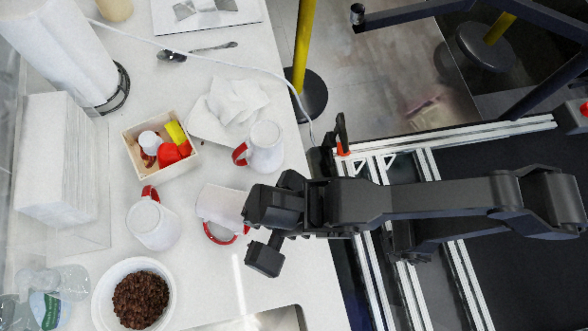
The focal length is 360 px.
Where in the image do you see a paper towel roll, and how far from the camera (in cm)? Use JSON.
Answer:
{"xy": [66, 47], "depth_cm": 65.7}

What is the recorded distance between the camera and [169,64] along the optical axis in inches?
36.37

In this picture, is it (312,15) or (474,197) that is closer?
(474,197)

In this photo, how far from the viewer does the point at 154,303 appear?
0.71 metres

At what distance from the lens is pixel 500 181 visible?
421 millimetres

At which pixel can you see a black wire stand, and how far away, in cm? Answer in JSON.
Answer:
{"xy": [124, 71], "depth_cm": 88.0}

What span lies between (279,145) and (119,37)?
56.5cm

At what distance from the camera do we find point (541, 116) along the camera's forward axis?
96.8cm

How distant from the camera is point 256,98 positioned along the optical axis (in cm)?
89.0

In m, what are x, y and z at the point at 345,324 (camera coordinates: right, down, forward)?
(0.102, 0.317, 0.737)

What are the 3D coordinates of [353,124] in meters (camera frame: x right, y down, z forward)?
(0.305, -0.212, 1.883)

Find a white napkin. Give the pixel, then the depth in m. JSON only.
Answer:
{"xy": [211, 123], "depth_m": 0.850}

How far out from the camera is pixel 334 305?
0.75 m

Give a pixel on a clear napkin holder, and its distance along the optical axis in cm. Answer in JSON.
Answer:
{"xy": [100, 235], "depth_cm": 70.8}

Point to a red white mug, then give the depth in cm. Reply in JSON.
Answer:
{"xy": [224, 210], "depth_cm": 72.1}

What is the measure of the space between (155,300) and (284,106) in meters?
0.52

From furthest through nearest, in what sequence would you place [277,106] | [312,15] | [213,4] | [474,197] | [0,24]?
[312,15], [213,4], [277,106], [0,24], [474,197]

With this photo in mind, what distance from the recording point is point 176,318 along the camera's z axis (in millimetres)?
714

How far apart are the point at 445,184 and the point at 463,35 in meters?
1.99

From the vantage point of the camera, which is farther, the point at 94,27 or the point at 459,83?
the point at 459,83

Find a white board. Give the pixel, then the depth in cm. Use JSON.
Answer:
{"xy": [231, 1], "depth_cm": 100.5}

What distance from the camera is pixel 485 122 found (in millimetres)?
971

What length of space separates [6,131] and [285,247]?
0.61 metres
